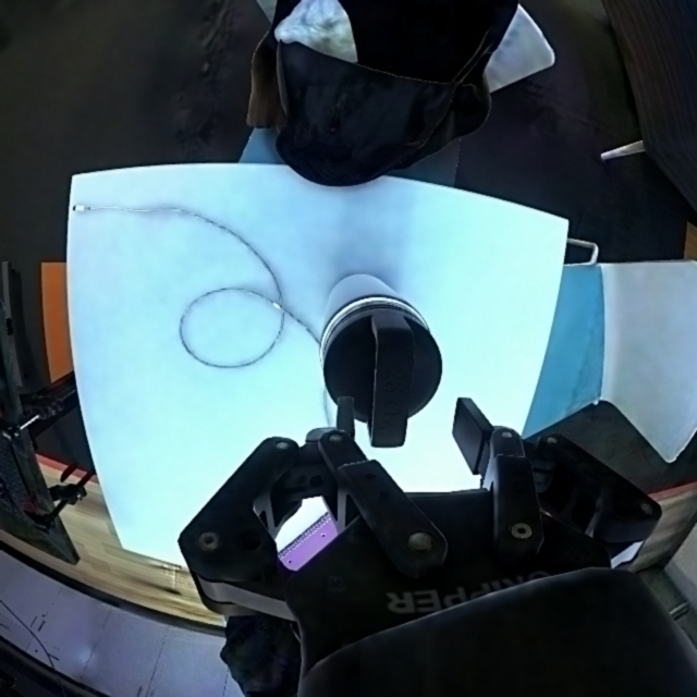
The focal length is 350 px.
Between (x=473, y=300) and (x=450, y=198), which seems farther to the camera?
(x=473, y=300)

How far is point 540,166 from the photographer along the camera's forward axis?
3.441 feet

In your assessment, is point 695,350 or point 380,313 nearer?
point 380,313

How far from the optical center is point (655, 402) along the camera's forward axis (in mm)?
610

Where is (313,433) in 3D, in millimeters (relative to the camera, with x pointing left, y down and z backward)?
(14, 34, -133)

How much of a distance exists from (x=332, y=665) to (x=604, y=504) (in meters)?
0.088

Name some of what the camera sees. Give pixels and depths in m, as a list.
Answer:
- white cable (277, 286): 0.427 m

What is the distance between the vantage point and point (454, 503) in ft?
0.292

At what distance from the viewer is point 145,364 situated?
45.8cm

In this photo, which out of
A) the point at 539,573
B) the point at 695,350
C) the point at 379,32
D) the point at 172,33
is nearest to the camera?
the point at 539,573

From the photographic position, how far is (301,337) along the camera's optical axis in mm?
454

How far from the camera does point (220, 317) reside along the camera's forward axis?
17.43 inches

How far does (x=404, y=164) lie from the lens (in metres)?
0.393

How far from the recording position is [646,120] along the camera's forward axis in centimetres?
70.4

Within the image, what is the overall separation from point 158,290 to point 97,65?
140.9cm

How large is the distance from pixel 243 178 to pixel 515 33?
45.5cm

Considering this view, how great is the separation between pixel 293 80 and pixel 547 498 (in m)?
0.479

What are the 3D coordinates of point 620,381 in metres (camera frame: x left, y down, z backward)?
(-0.735, 0.090, -0.737)
